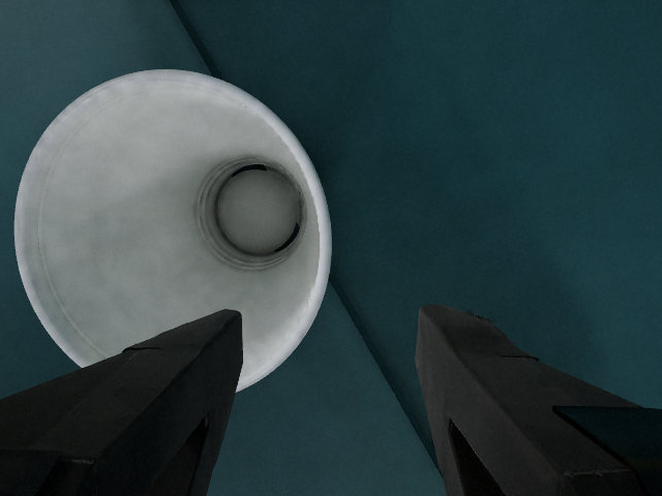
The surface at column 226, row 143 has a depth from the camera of 276 millimeters.
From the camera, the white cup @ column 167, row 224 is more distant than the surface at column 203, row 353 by 146 millimeters.
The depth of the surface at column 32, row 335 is 322 millimeters.
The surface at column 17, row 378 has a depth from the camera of 326 millimeters.
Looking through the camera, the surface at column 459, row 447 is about 142 millimeters away.
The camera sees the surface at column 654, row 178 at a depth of 273 millimeters.
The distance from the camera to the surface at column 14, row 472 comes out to 89 millimeters.
